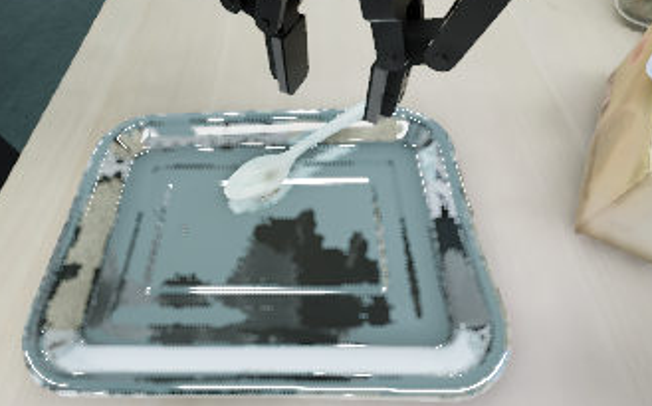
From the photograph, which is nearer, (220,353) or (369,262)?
(220,353)

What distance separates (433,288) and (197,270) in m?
0.142

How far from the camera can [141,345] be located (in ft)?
0.689

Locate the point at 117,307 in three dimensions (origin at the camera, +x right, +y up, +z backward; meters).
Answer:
(-0.125, -0.062, -0.220)

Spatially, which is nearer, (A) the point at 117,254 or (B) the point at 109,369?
(B) the point at 109,369

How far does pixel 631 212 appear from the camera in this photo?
0.216 m

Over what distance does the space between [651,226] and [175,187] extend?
28.5cm

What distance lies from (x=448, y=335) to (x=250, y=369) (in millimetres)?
107

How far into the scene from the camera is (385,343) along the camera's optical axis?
215 mm

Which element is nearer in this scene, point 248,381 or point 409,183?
point 248,381

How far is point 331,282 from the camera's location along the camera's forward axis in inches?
9.05

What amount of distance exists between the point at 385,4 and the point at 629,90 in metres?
0.220

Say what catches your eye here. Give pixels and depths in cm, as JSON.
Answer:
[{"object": "silver metal tray", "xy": [274, 278], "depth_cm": 23.0}, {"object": "white spoon", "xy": [250, 179], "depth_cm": 26.1}]

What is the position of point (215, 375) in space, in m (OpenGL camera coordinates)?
(-0.056, -0.083, -0.189)

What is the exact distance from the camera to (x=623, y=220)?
0.731 ft

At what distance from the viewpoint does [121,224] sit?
9.65 inches

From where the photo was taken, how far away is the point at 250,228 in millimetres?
246

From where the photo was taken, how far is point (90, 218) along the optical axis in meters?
0.233
